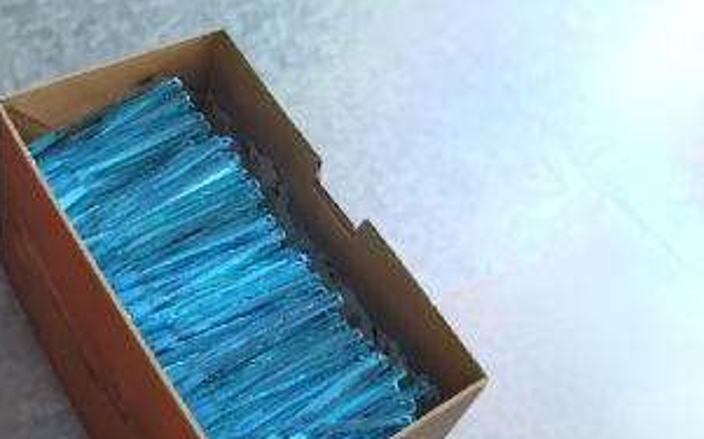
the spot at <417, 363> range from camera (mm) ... 745
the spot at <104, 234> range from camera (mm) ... 734
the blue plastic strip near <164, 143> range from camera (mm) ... 804
